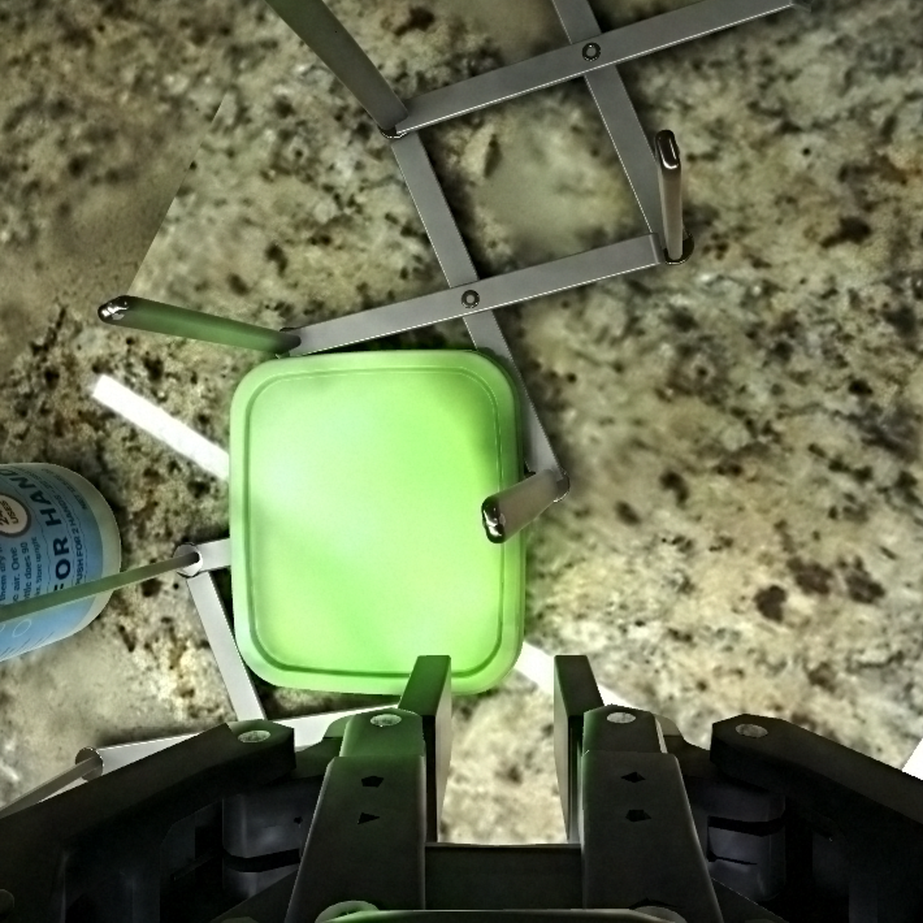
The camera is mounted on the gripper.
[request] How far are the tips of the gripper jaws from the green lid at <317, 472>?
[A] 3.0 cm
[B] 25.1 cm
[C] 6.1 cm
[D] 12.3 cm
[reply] D
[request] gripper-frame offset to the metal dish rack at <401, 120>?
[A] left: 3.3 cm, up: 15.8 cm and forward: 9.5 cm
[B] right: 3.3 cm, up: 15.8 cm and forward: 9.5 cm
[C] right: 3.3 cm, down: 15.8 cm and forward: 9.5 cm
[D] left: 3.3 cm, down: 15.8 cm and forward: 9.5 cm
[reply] A
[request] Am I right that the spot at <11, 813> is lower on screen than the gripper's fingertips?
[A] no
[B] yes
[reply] B
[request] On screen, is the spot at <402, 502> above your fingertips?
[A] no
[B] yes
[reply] B
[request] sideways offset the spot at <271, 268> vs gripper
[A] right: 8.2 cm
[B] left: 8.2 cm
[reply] B
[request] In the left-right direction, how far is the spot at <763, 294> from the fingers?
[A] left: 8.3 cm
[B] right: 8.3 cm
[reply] B
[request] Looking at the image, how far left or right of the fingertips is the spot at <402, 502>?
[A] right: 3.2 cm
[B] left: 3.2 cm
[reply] B
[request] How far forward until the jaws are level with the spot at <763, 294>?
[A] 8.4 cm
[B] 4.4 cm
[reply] A
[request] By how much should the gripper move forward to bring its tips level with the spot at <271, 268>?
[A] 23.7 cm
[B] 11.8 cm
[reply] B
